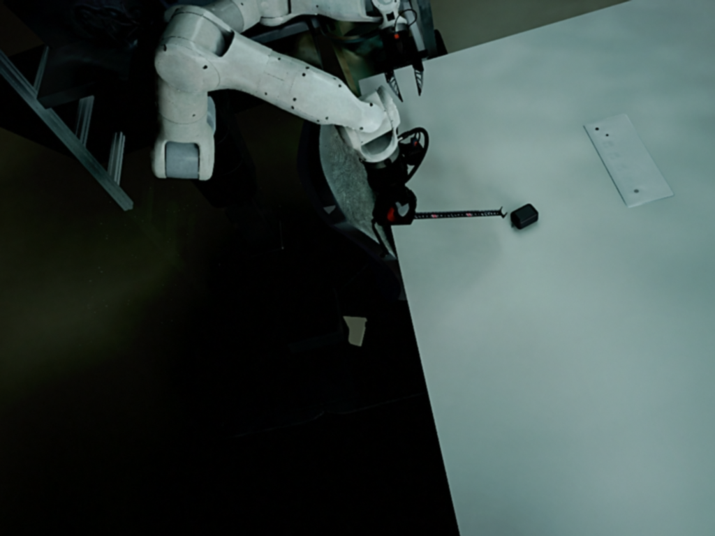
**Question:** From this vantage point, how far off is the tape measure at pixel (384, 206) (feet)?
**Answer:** Looking through the camera, the tape measure at pixel (384, 206) is about 3.9 ft away.

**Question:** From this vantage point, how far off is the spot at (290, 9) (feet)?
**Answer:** Looking through the camera, the spot at (290, 9) is about 5.3 ft away.

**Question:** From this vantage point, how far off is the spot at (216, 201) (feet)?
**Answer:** Looking through the camera, the spot at (216, 201) is about 5.0 ft away.

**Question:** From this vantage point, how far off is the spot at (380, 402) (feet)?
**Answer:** Looking through the camera, the spot at (380, 402) is about 6.7 ft away.

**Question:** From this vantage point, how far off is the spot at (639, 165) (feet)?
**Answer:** Looking through the camera, the spot at (639, 165) is about 4.9 ft away.

